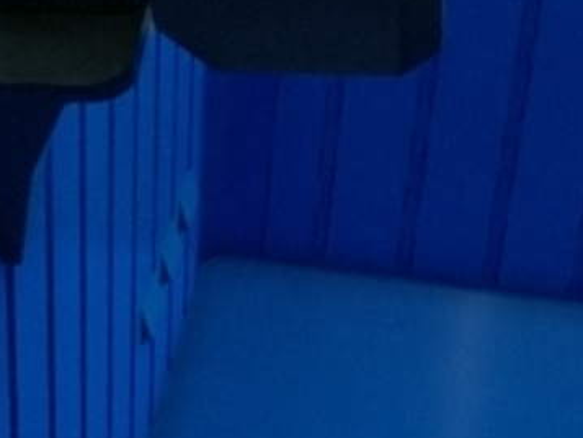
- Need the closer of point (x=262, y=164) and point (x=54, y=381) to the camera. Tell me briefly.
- It looks like point (x=54, y=381) is nearer.
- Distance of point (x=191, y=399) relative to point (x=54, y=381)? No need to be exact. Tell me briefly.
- 17 cm or so.
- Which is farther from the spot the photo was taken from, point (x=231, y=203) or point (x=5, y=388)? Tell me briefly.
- The farther one is point (x=231, y=203).
